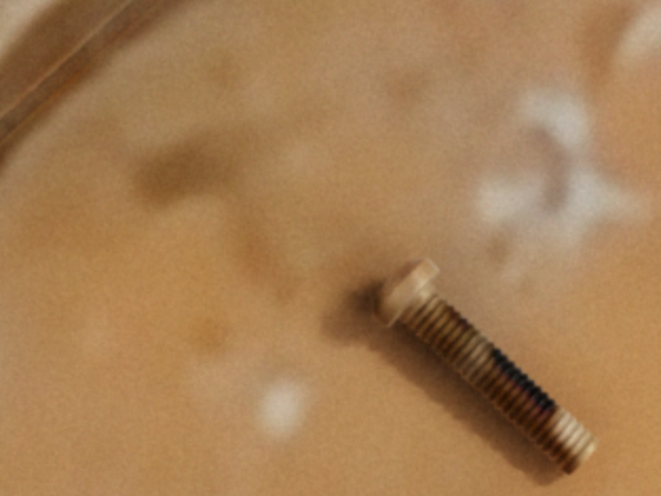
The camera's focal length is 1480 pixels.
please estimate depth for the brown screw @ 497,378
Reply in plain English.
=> The brown screw @ 497,378 sits 159 millimeters from the camera.
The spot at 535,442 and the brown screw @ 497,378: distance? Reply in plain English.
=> Measured in 3D, the distance from the spot at 535,442 to the brown screw @ 497,378 is 8 millimeters.
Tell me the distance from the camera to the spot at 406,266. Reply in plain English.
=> The z-distance from the camera to the spot at 406,266 is 160 millimeters.
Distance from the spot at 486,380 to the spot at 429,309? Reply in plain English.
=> The actual distance between the spot at 429,309 and the spot at 486,380 is close to 10 millimeters.
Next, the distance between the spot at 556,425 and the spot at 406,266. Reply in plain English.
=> The distance of the spot at 556,425 from the spot at 406,266 is about 24 millimeters.
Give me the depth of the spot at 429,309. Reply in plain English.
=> From the viewpoint of this photo, the spot at 429,309 is 160 millimeters away.
